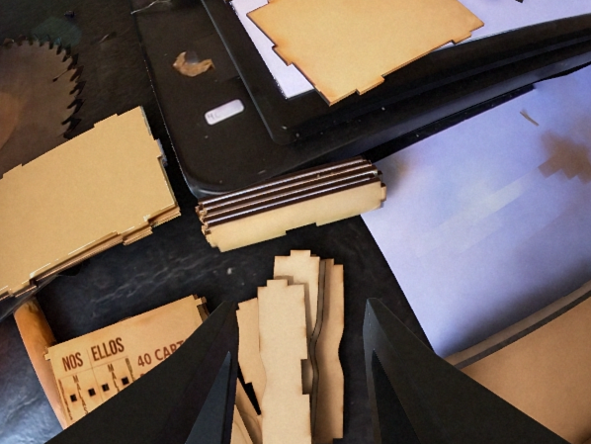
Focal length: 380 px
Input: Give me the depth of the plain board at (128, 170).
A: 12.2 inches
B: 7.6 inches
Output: B: 7.6 inches
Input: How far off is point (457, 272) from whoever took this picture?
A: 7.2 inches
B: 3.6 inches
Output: A: 7.2 inches
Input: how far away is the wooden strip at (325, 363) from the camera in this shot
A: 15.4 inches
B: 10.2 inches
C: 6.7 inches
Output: C: 6.7 inches
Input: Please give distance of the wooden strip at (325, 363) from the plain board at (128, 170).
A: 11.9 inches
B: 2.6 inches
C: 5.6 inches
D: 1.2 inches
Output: C: 5.6 inches
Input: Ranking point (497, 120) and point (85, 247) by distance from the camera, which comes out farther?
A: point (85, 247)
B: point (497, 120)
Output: B: point (497, 120)
